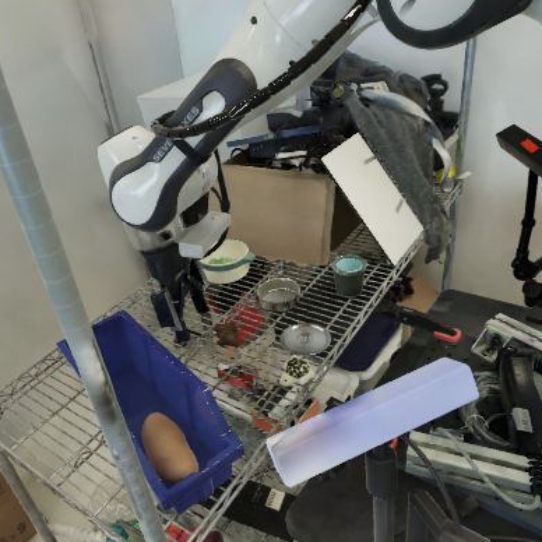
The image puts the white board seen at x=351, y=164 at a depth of 48 inches.
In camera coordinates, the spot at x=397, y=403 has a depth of 16 inches.
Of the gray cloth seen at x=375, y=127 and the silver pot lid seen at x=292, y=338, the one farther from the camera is the gray cloth.
